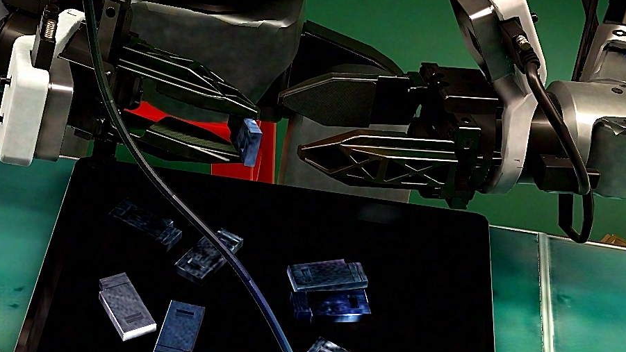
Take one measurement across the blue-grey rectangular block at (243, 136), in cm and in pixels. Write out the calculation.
Real span ~ 2.0 cm
Edge pixels: (239, 156), (247, 118)
Apparent span = sqrt((247 - 239)**2 + (156 - 118)**2) = 39 px
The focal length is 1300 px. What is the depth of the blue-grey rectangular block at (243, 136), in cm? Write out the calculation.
Distance = focal length * real span / apparent span = 1300 * 2.0 / 39 = 66.7 cm
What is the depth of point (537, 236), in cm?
78.0
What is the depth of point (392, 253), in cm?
75.0
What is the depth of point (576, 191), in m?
0.67
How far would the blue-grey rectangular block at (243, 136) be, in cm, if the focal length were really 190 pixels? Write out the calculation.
Distance = focal length * real span / apparent span = 190 * 2.0 / 39 = 9.7 cm
